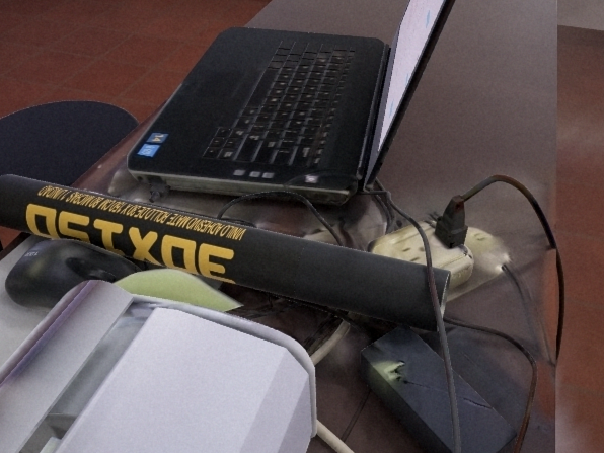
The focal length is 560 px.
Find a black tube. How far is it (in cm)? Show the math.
Pixel: (213, 245)
Edges: (137, 259), (150, 204)
Apparent size = √((150 - 137)² + (259 - 204)²) = 57 px
True size ≈ 4.8 cm
Depth = focal length × true size / apparent size = 560 × 4.8 / 57 = 47.2 cm
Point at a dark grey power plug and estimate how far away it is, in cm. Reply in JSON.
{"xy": [454, 217], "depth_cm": 48.0}
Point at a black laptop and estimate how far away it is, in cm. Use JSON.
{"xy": [214, 142], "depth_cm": 60.5}
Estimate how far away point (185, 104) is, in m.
0.662
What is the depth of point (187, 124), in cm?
63.1
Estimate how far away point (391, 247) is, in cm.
49.4
